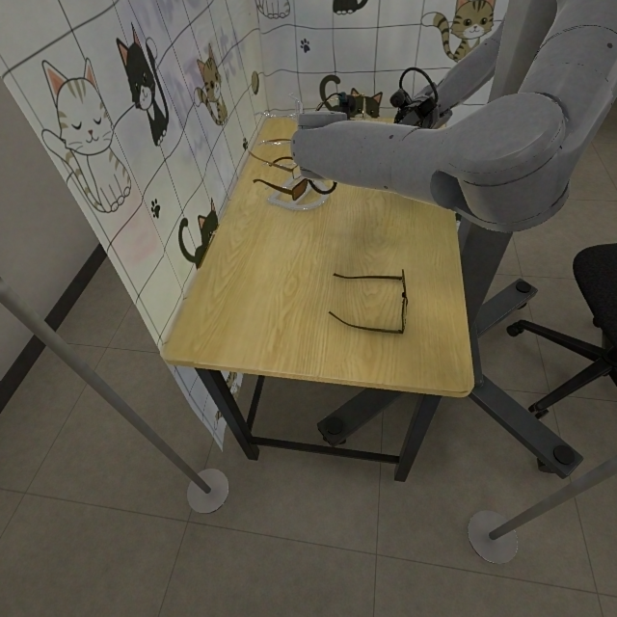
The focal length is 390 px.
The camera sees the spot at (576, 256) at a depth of 1.22 metres.
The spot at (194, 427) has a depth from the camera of 1.46 metres.
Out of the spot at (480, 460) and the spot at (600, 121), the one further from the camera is the spot at (480, 460).
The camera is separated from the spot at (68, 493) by 1.34 metres.
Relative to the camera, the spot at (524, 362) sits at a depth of 1.53 metres.
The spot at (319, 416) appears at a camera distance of 1.45 metres.
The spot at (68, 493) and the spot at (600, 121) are 1.68 metres apart.
